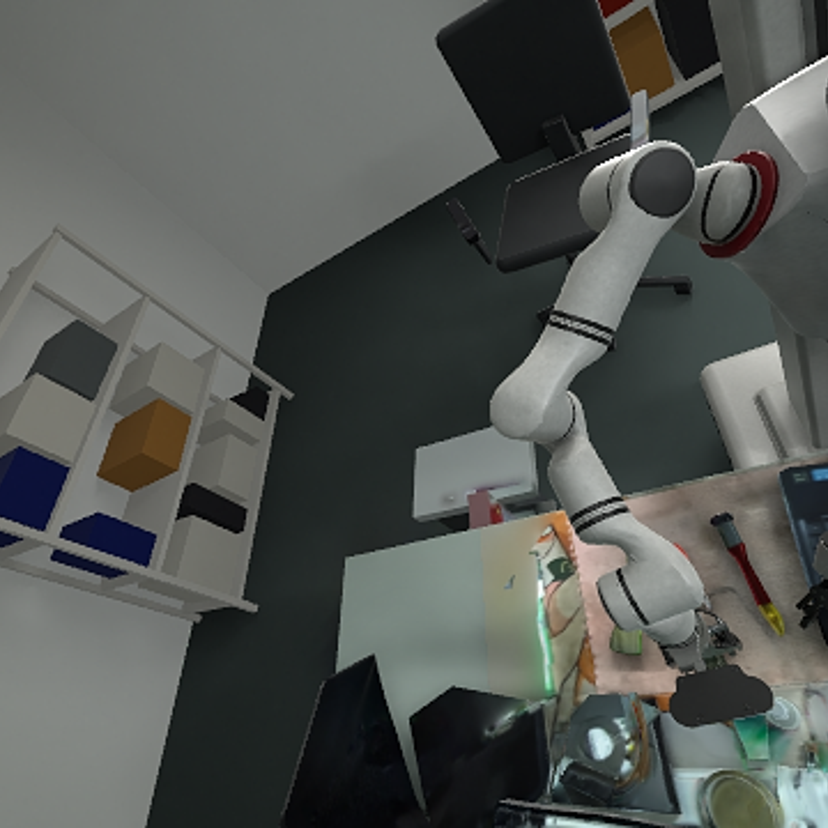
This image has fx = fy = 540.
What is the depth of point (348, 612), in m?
1.167
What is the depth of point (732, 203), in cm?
54.4
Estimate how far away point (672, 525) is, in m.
0.863
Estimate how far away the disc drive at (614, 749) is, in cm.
71.0
